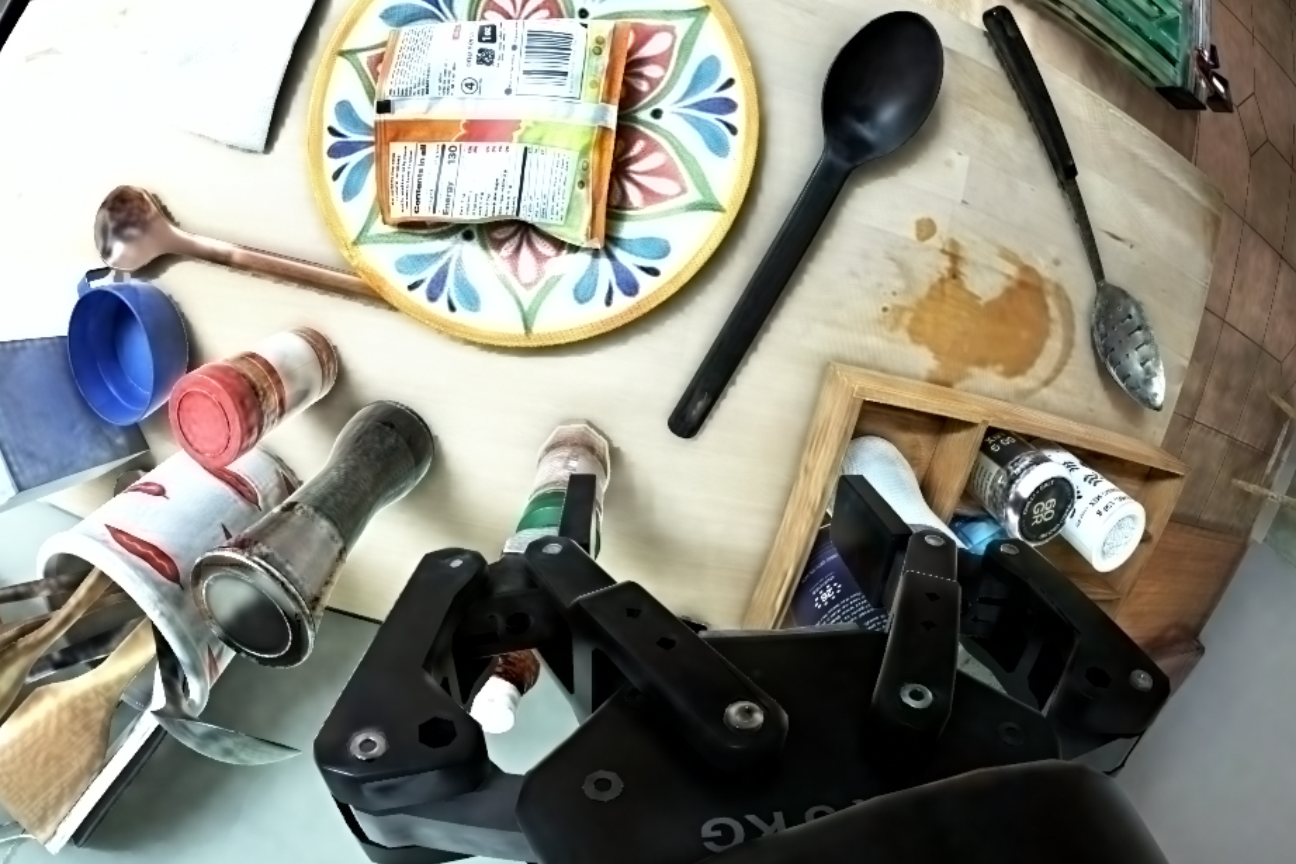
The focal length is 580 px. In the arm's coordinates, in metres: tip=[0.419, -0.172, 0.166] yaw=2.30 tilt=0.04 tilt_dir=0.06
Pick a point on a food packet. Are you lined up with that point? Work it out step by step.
Food packet: at (496, 118)
Where the gripper would land: (669, 341)
Gap right in the image: about -0.096 m
Gap up in the image: about 0.131 m
Image right, in the arm's axes = (cos(yaw), sin(yaw)) = (cos(2.30), sin(2.30)) = (-0.666, 0.746)
Image up, in the arm's axes = (-sin(yaw), cos(yaw)) = (-0.746, -0.666)
Move = gap right * image right + gap up * image up = -0.096 * (-0.666, 0.746) + 0.131 * (-0.746, -0.666) = (-0.034, -0.159) m
Goal = tip + move = (0.419, -0.172) + (-0.034, -0.159) = (0.385, -0.331) m
Distance to move = sqrt((-0.034)^2 + (-0.159)^2) = 0.163 m
Lined up (within 0.02 m)? 0.163 >= 0.02, so no
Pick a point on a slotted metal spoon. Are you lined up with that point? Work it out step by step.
Slotted metal spoon: at (1036, 100)
Where the gripper would land: (669, 341)
Gap right in the image: about 0.241 m
Gap up in the image: about 0.181 m
Image right, in the arm's axes = (cos(yaw), sin(yaw)) = (cos(2.30), sin(2.30)) = (-0.666, 0.746)
Image up, in the arm's axes = (-sin(yaw), cos(yaw)) = (-0.746, -0.666)
Move = gap right * image right + gap up * image up = 0.241 * (-0.666, 0.746) + 0.181 * (-0.746, -0.666) = (-0.296, 0.059) m
Goal = tip + move = (0.419, -0.172) + (-0.296, 0.059) = (0.123, -0.113) m
Distance to move = sqrt((-0.296)^2 + 0.059^2) = 0.302 m
Lined up (within 0.02 m)? 0.302 >= 0.02, so no
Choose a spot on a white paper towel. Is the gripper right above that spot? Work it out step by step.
White paper towel: at (255, 25)
Where the gripper would land: (669, 341)
Gap right in the image: about -0.262 m
Gap up in the image: about 0.223 m
Image right, in the arm's axes = (cos(yaw), sin(yaw)) = (cos(2.30), sin(2.30)) = (-0.666, 0.746)
Image up, in the arm's axes = (-sin(yaw), cos(yaw)) = (-0.746, -0.666)
Move = gap right * image right + gap up * image up = -0.262 * (-0.666, 0.746) + 0.223 * (-0.746, -0.666) = (0.008, -0.344) m
Goal = tip + move = (0.419, -0.172) + (0.008, -0.344) = (0.427, -0.516) m
Distance to move = sqrt(0.008^2 + (-0.344)^2) = 0.344 m
Lined up (within 0.02 m)? 0.344 >= 0.02, so no
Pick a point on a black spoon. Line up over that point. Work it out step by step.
Black spoon: at (890, 49)
Where the gripper would land: (669, 341)
Gap right in the image: about 0.129 m
Gap up in the image: about 0.189 m
Image right, in the arm's axes = (cos(yaw), sin(yaw)) = (cos(2.30), sin(2.30)) = (-0.666, 0.746)
Image up, in the arm's axes = (-sin(yaw), cos(yaw)) = (-0.746, -0.666)
Move = gap right * image right + gap up * image up = 0.129 * (-0.666, 0.746) + 0.189 * (-0.746, -0.666) = (-0.227, -0.030) m
Goal = tip + move = (0.419, -0.172) + (-0.227, -0.030) = (0.192, -0.202) m
Distance to move = sqrt((-0.227)^2 + (-0.030)^2) = 0.229 m
Lined up already (within 0.02 m)? 0.229 >= 0.02, so no
